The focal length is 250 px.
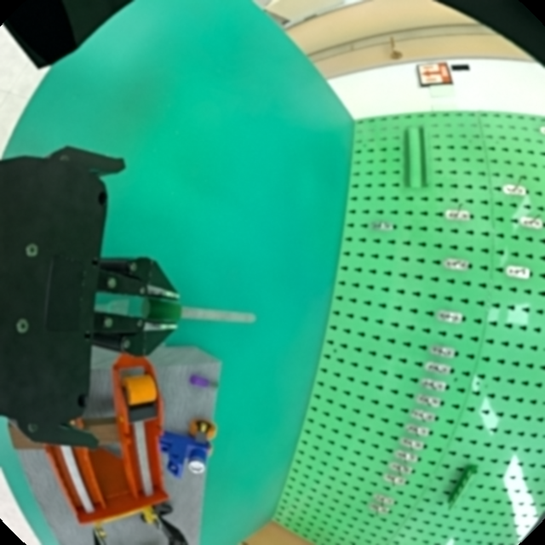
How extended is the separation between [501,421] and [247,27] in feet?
4.025

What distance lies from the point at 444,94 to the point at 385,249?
0.838 metres

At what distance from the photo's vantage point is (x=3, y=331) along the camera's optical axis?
3.1cm

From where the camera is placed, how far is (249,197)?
490 millimetres

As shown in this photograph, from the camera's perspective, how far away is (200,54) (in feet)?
1.113

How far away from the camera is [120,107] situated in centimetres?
26.5

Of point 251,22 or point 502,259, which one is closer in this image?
point 251,22

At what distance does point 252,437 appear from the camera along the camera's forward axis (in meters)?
0.582

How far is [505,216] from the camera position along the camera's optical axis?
0.502 meters

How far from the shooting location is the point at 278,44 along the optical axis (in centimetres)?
49.1

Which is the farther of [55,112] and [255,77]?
[255,77]

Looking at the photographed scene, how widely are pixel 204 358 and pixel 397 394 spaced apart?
59.3cm

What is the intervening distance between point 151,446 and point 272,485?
0.814m

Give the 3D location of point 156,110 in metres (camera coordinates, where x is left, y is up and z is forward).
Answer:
(0.181, 0.253, 0.309)

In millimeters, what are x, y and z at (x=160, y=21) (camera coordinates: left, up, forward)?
(199, 446, 258)

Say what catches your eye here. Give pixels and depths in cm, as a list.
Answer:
- blue wheeled assembly (206, 431): 29.9 cm
- shaft (172, 313): 17.1 cm
- rod roller assembly (131, 392): 15.6 cm

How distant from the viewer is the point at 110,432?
0.529 ft

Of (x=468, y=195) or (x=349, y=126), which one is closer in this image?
(x=468, y=195)
